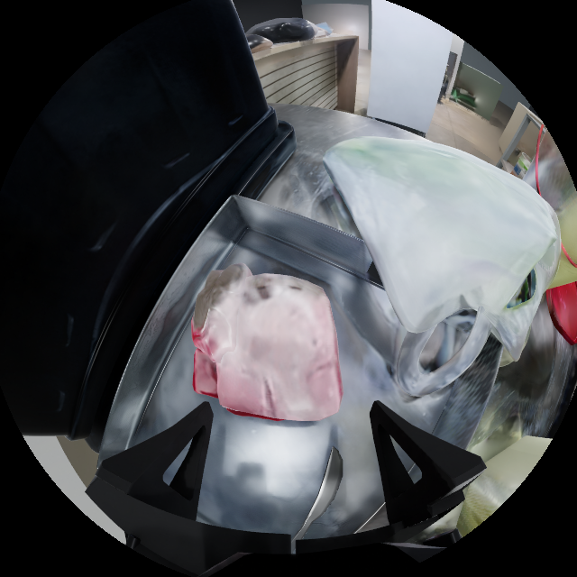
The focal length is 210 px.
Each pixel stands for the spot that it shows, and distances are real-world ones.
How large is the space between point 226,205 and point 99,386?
0.245 meters

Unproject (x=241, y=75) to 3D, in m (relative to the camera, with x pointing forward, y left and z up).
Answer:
(0.147, 0.055, 0.246)

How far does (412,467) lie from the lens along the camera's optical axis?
13.3 cm

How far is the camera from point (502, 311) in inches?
4.32

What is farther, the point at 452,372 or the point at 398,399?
the point at 398,399

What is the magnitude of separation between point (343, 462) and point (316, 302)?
161mm

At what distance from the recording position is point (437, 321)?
0.449ft

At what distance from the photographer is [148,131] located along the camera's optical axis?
10.9cm

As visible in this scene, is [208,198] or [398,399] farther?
[208,198]

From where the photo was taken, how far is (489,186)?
0.087 meters

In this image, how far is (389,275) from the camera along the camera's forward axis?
14.8 cm

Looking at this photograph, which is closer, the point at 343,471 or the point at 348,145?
the point at 343,471

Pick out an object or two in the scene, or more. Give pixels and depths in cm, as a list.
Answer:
- white plastic lettuce bag (430,224): 12.2 cm
- steel knife (323,496): 13.4 cm
- pink packaged meat (282,359): 15.1 cm

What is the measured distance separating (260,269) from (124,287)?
14.1 centimetres

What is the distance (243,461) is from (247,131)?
376 mm

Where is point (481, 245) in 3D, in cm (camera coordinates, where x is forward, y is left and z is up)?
(10.2, -13.8, 3.1)

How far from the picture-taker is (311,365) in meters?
0.146

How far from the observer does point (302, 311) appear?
6.28 inches
